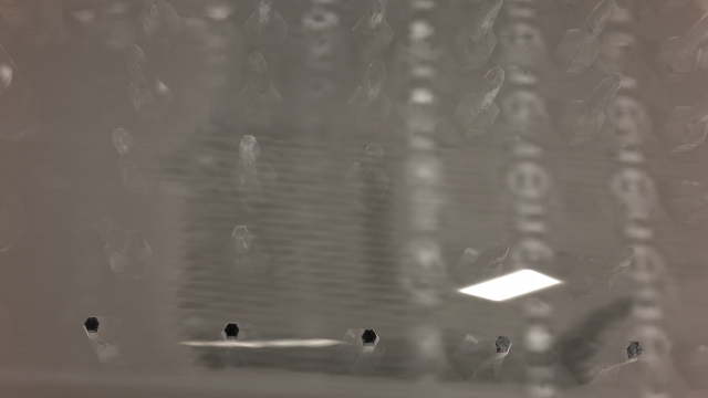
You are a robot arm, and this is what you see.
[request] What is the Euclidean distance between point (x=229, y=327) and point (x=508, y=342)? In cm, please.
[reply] approximately 2.3 cm
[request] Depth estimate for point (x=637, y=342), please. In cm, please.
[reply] approximately 6.6 cm
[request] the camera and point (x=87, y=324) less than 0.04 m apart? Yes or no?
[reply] no
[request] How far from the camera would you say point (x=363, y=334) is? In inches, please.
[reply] approximately 2.5 in
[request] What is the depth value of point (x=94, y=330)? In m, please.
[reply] approximately 0.063 m
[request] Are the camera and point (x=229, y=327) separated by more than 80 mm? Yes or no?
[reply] no
